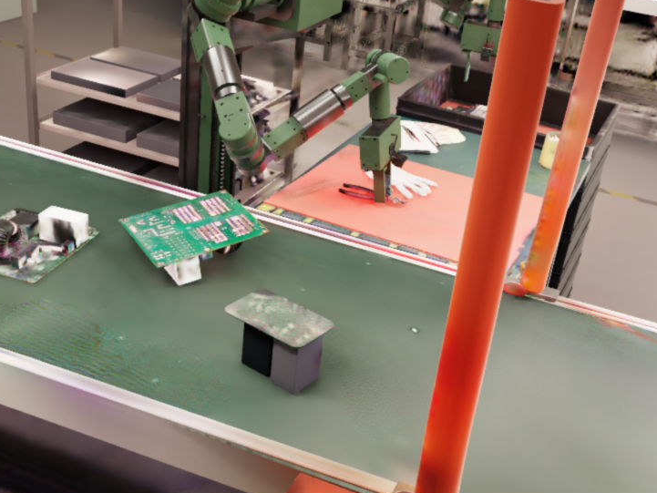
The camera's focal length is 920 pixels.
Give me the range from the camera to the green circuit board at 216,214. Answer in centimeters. 169cm
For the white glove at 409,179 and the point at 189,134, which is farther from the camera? the point at 189,134
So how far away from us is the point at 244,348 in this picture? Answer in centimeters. 138cm
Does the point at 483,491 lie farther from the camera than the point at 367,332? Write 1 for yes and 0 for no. 0
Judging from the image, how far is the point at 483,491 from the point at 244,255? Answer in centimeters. 70cm
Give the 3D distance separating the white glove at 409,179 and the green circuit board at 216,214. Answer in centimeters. 56cm
